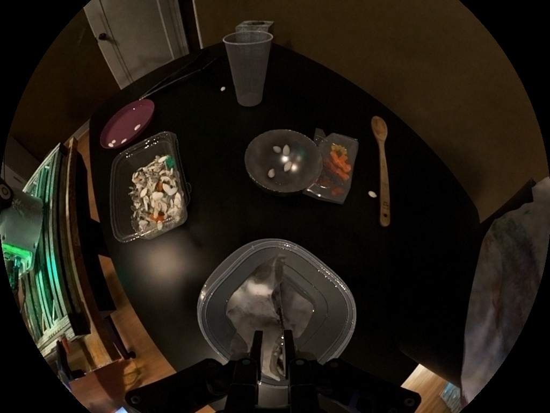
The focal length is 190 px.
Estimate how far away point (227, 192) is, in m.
0.323
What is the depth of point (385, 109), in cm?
45.6
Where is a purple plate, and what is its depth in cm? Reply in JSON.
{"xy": [128, 120], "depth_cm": 39.1}
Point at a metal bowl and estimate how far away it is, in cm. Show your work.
Position in the image: (258, 149)
Endpoints: (244, 163), (323, 163)
Size in pixels = 323 − 244 = 79 px
True size ≈ 12.5 cm
Depth = focal length × true size ÷ size in pixels = 190 × 12.5 ÷ 79 = 30.1 cm
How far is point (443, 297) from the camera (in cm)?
14.2
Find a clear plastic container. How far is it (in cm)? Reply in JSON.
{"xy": [126, 233], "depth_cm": 23.3}
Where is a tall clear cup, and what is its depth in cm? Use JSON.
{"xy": [247, 58], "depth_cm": 27.8}
